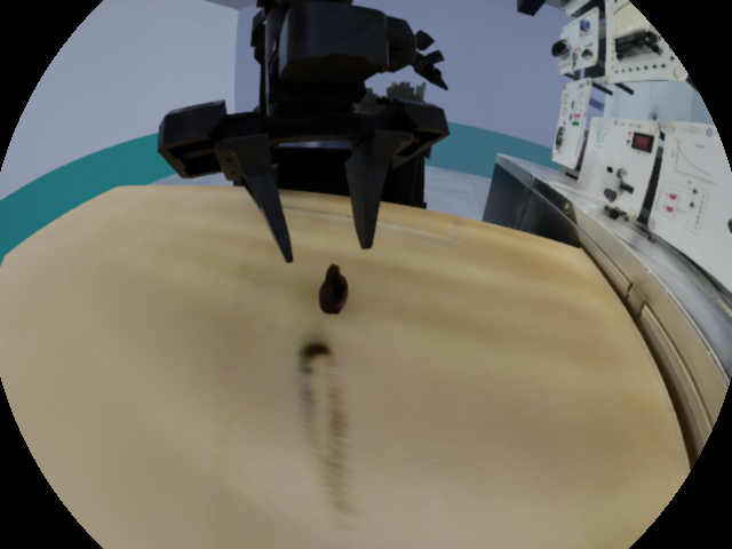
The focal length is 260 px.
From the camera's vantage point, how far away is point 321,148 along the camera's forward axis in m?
0.366

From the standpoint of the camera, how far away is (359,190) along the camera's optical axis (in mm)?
166

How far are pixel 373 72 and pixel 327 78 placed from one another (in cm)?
2.6

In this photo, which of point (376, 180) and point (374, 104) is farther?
point (374, 104)

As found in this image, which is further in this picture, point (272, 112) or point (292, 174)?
point (292, 174)

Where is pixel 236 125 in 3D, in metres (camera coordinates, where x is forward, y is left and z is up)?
(0.116, 0.071, 0.082)

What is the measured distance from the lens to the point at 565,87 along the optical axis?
1.987ft

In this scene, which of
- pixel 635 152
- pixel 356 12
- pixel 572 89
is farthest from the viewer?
pixel 572 89

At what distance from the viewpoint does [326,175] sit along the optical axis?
441 mm

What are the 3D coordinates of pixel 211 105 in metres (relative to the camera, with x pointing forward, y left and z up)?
(0.101, 0.082, 0.089)

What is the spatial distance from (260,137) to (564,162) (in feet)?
3.317

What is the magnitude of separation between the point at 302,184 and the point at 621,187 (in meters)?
0.748

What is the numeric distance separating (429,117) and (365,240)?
95mm

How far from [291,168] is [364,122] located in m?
0.321

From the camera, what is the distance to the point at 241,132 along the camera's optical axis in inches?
4.62

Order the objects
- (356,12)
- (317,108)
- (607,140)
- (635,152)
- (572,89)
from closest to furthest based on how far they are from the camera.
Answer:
(356,12) < (317,108) < (635,152) < (607,140) < (572,89)

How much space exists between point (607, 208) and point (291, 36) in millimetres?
526

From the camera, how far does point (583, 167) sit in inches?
22.33

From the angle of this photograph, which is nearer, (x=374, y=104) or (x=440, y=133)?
(x=440, y=133)

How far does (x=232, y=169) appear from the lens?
0.140 m

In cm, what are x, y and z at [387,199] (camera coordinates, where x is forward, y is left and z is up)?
(62.3, -5.2, 18.4)

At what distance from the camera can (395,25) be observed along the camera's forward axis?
0.084 metres

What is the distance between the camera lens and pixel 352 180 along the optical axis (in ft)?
0.580
